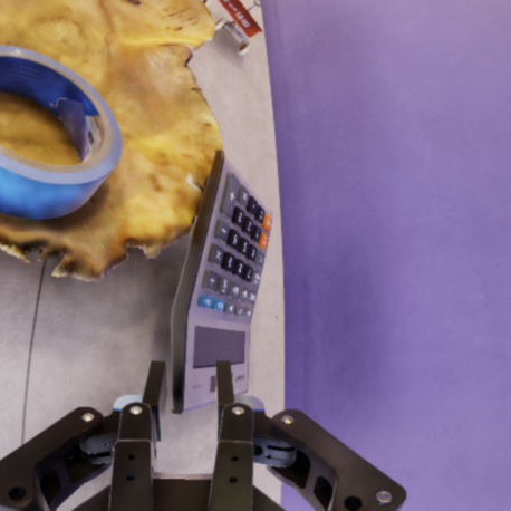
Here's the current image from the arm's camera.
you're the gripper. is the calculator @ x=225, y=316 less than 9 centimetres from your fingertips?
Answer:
yes
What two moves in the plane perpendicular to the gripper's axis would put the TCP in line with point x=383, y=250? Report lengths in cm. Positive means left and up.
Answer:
-16.8, 3.0
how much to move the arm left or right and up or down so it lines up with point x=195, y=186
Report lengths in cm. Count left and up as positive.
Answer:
-0.1, 8.9
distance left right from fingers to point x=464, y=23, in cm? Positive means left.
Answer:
-28.9
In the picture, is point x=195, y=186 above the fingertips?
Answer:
yes
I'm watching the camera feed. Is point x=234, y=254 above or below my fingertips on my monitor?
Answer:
above
